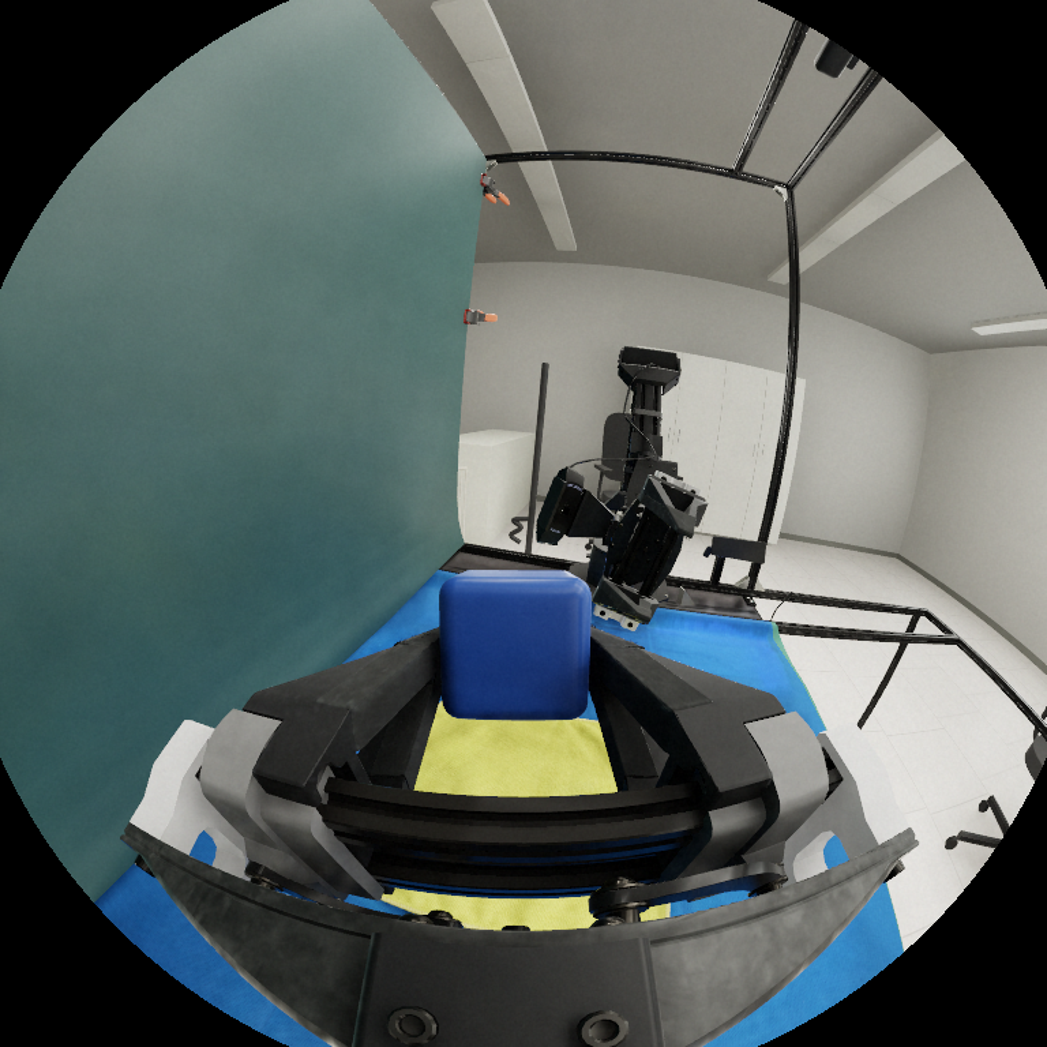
Input: The blue cube width?
Output: approximately 4.4 cm
